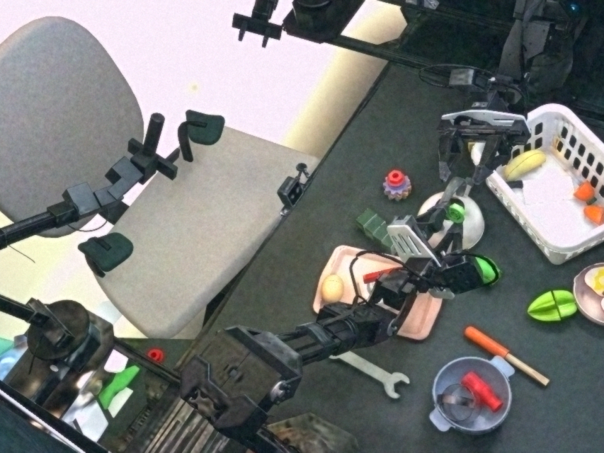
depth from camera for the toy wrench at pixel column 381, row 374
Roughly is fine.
Close to 120 cm.
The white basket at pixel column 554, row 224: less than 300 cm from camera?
Yes
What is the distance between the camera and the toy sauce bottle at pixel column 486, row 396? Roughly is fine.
112 cm or so.
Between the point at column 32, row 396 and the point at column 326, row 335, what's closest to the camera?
The closer one is the point at column 326, row 335.
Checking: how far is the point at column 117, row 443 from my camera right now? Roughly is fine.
That's 123 cm.
